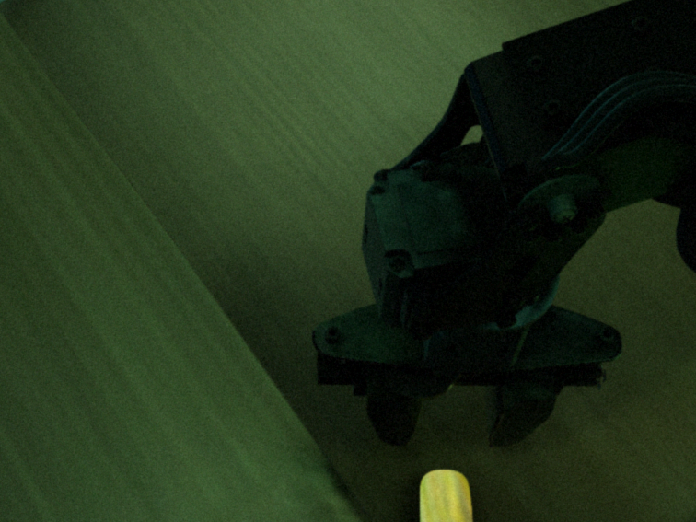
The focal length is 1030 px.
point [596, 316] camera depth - 41.8 cm
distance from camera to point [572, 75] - 22.9 cm
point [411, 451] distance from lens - 40.0 cm
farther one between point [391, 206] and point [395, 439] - point [395, 439]
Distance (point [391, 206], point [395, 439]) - 13.8 cm
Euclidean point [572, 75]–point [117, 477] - 15.6 cm
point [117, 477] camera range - 27.5 cm
